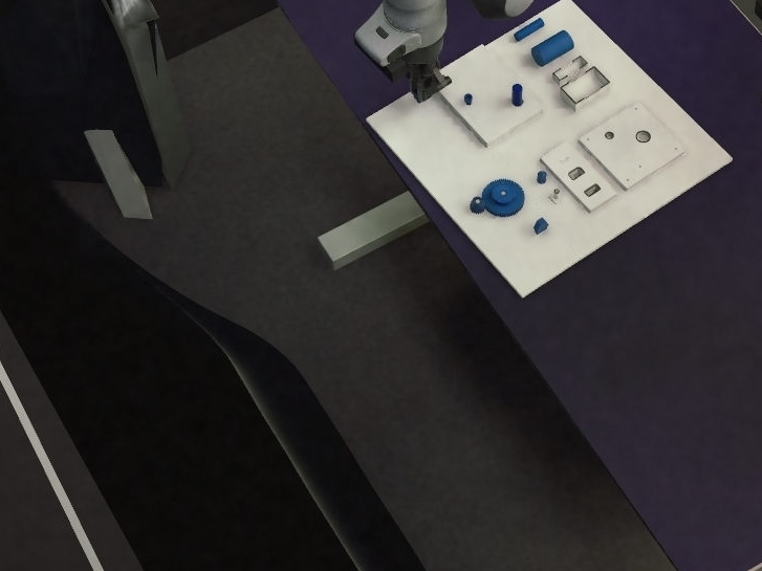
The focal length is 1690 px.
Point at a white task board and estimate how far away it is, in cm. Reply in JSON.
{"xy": [591, 105], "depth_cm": 252.8}
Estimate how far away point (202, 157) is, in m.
3.586
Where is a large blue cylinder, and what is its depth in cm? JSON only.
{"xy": [559, 47], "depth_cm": 255.5}
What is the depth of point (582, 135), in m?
2.491
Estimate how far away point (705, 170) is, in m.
2.449
